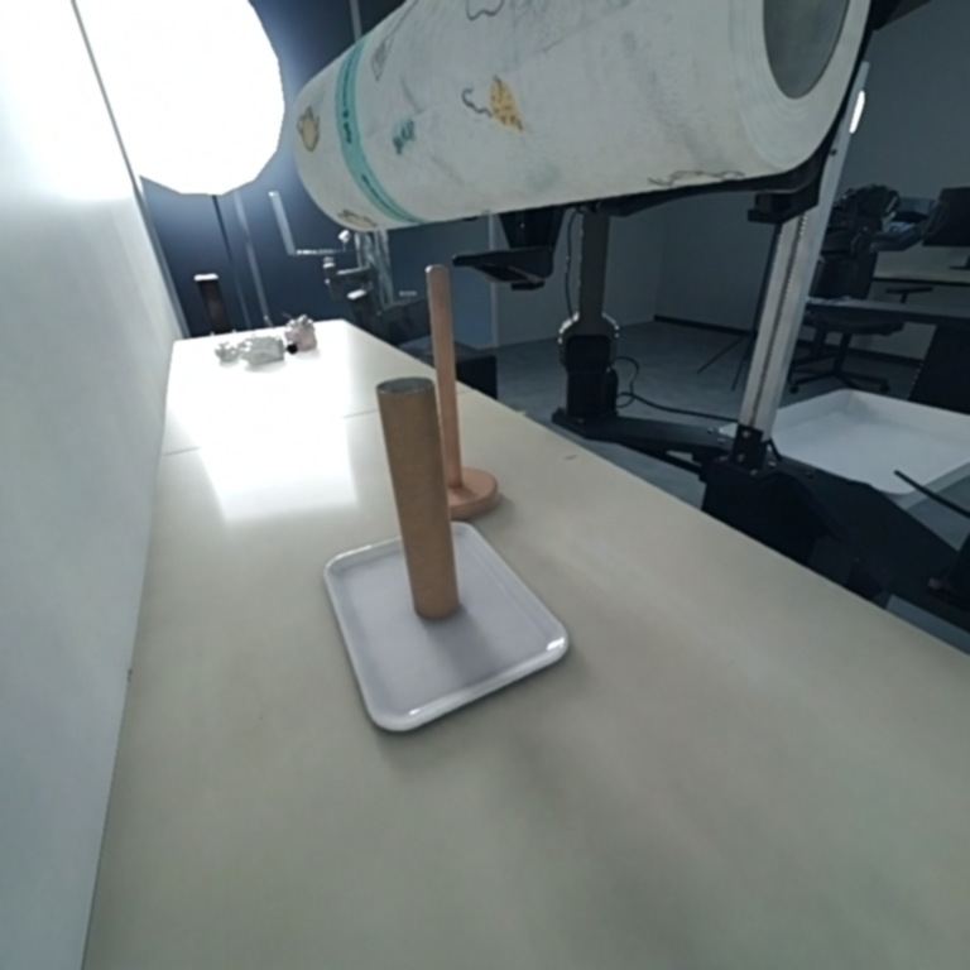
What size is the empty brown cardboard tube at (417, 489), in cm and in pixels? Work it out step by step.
True size: about 24.5 cm
Opposite edges: (404, 377), (434, 620)
Size in the image = sqrt((434 - 404)^2 + (620 - 377)^2) = 245 px
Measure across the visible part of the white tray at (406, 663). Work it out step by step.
True size: about 19.5 cm
Opposite edges: (348, 651), (530, 590)
Size in the image = sqrt((530 - 348)^2 + (651 - 590)^2) = 192 px
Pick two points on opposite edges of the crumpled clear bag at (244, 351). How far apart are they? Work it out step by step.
True size: about 22.5 cm
Opposite edges: (216, 357), (284, 343)
Size in the image = sqrt((284 - 216)^2 + (357 - 343)^2) = 69 px
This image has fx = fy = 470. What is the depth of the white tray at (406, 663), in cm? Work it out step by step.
Distance = focal length * true size / size in the image = 470 * 19.5 / 192 = 47.7 cm
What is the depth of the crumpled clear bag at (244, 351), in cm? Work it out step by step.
Distance = focal length * true size / size in the image = 470 * 22.5 / 69 = 153.3 cm
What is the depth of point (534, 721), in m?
0.39
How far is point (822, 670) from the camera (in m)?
0.43
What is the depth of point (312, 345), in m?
1.66
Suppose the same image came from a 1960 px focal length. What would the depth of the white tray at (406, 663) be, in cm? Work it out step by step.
Distance = focal length * true size / size in the image = 1960 * 19.5 / 192 = 199.1 cm
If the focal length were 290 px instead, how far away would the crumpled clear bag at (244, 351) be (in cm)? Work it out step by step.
Distance = focal length * true size / size in the image = 290 * 22.5 / 69 = 94.6 cm
